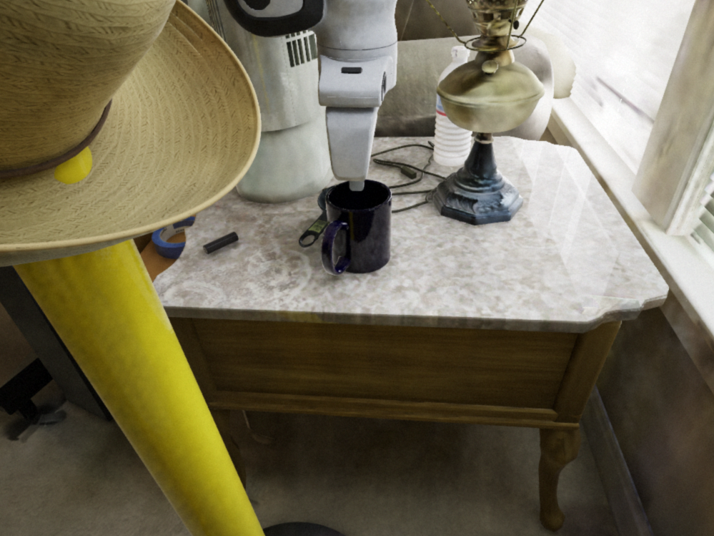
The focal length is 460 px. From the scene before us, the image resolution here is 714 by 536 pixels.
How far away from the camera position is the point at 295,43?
0.699 m

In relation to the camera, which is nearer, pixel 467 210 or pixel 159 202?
pixel 159 202

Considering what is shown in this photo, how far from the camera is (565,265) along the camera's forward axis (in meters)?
0.600

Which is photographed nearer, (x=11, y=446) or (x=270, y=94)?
(x=270, y=94)

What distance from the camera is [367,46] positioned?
0.470 metres

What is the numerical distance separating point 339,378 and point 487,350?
21.2 centimetres

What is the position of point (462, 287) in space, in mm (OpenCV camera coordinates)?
(131, 24, 573)

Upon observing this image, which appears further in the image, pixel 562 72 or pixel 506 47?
pixel 562 72

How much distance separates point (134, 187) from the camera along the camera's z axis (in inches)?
9.92

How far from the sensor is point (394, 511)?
0.900 m

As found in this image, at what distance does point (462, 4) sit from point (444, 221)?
55.5 cm

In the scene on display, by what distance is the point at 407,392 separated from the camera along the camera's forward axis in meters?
0.674

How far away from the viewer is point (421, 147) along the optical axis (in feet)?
2.983

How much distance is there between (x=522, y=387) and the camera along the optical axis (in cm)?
64.3

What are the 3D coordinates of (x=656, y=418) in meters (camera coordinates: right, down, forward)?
(0.486, 0.244, 0.750)

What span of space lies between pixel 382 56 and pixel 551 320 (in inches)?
13.43

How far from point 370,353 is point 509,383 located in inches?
7.78
